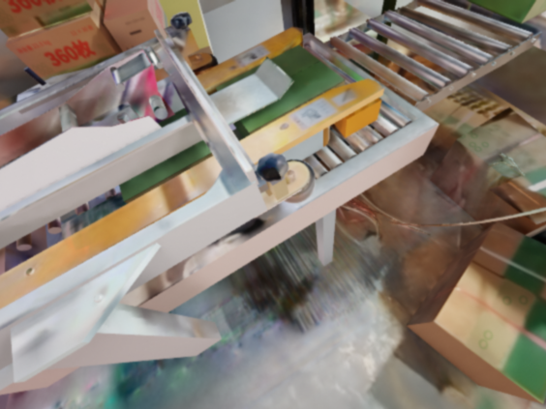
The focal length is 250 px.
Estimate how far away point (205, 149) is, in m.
0.504
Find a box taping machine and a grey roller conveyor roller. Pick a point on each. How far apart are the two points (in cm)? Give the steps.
Box taping machine: at (10, 178), depth ≈ 39.3 cm
Grey roller conveyor roller: at (428, 73), depth ≈ 63.0 cm
Offset across the image ≈ 85.0 cm
Depth offset = 63.0 - 39.3 = 23.7 cm
Distance = √(offset across the image² + depth offset²) = √(85.0² + 23.7²) = 88.2 cm
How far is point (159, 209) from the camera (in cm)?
45.8
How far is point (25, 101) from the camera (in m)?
0.562
